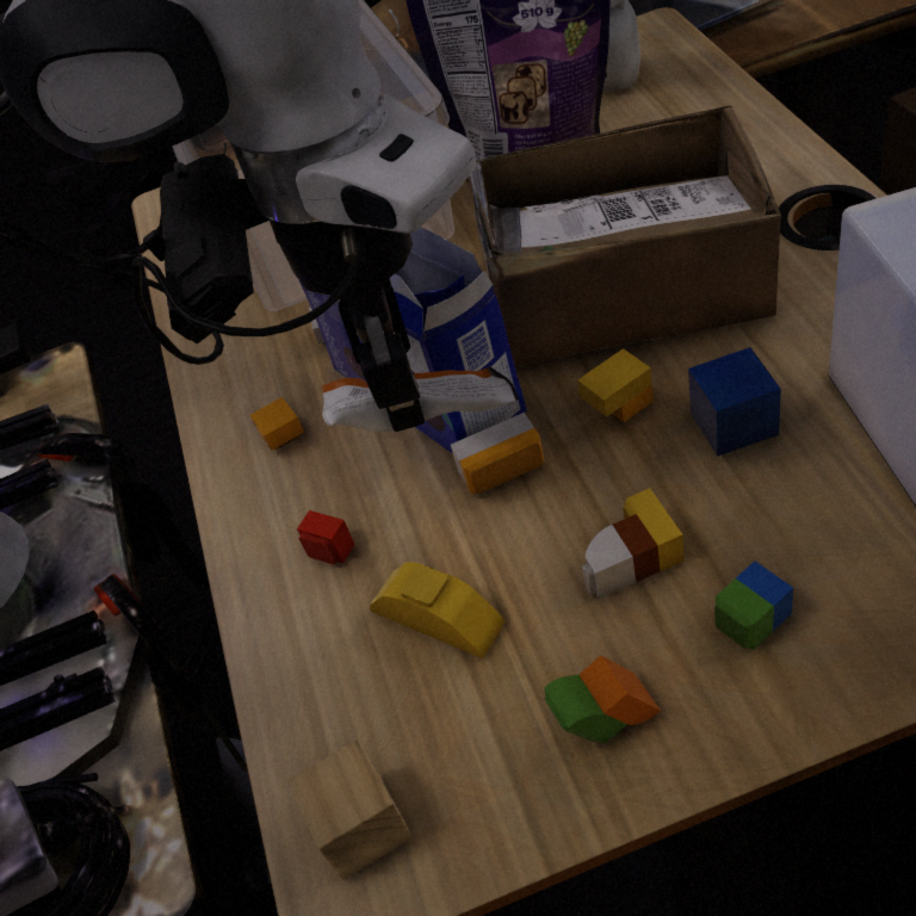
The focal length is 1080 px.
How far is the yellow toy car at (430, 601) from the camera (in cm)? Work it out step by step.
Real span ≈ 8.9 cm
Endpoints: (385, 582), (499, 630)
Span in the image = √((499 - 385)² + (630 - 582)²) = 124 px
Depth = focal length × real span / span in the image = 1080 × 8.9 / 124 = 77.5 cm
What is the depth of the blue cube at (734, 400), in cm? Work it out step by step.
Real span ≈ 7.0 cm
Endpoints: (720, 358), (750, 444)
Span in the image = √((750 - 720)² + (444 - 358)²) = 91 px
Depth = focal length × real span / span in the image = 1080 × 7.0 / 91 = 83.1 cm
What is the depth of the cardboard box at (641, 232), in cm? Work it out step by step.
Real span ≈ 23.2 cm
Endpoints: (485, 265), (777, 205)
Span in the image = √((777 - 485)² + (265 - 205)²) = 298 px
Depth = focal length × real span / span in the image = 1080 × 23.2 / 298 = 84.1 cm
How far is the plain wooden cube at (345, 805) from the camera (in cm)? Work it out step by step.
Real span ≈ 7.1 cm
Endpoints: (320, 760), (376, 859)
Span in the image = √((376 - 320)² + (859 - 760)²) = 114 px
Depth = focal length × real span / span in the image = 1080 × 7.1 / 114 = 67.3 cm
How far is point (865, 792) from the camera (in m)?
1.492
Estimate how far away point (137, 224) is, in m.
1.198
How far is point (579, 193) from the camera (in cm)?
98.8
